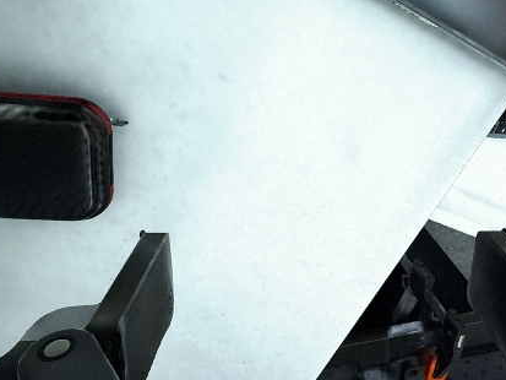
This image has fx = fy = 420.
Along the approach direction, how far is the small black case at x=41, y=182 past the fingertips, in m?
Something like 0.091 meters.
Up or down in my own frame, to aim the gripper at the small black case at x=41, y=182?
You'd move down.
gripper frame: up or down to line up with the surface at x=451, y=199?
It's down in the gripper's frame.
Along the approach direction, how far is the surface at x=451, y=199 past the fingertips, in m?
Something like 0.292 meters.
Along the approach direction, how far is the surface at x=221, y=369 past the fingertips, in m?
Something like 0.157 meters.
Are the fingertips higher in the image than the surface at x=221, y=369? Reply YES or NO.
YES.
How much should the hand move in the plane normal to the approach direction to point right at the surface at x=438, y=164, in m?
It's 0.100 meters to the right and 0.034 meters down in the gripper's frame.
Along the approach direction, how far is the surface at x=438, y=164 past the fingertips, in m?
Something like 0.160 meters.
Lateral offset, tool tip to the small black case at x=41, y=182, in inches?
Approximately 5.4 inches to the left.
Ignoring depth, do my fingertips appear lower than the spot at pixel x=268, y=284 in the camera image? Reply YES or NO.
NO.
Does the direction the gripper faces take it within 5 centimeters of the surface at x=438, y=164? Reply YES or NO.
NO
